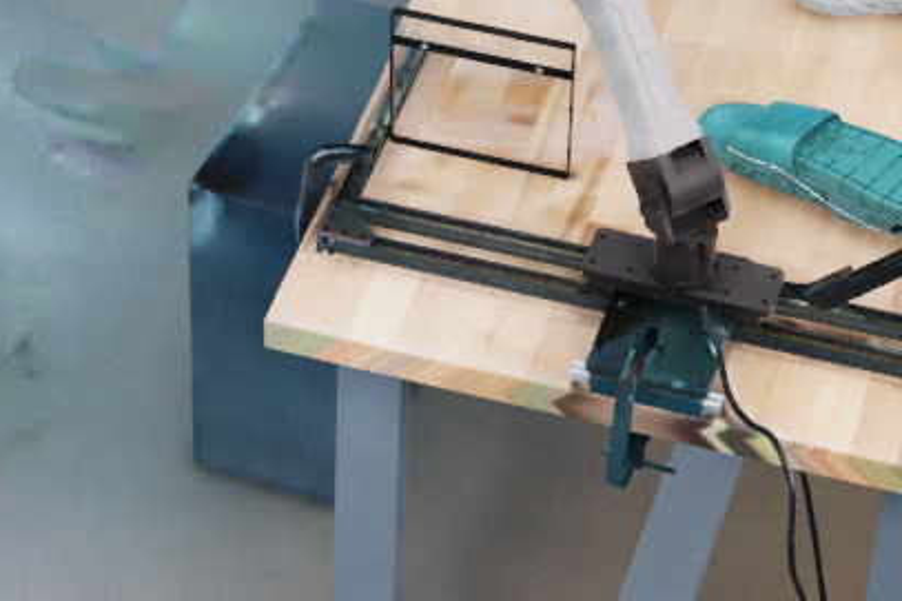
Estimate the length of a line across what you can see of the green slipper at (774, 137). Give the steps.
Physical span ≈ 9.7 cm
Endpoints: (759, 183), (787, 102)
Span in pixels = √((787 - 759)² + (183 - 102)²) = 86 px
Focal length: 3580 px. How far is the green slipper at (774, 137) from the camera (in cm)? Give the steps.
Distance from the camera = focal length × physical span / span in pixels = 3580 × 9.7 / 86 = 403.8 cm
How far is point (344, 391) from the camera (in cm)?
380.1
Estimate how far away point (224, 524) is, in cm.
463.5
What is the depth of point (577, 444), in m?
4.74
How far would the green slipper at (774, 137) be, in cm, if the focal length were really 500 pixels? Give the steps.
Distance from the camera = focal length × physical span / span in pixels = 500 × 9.7 / 86 = 56.4 cm
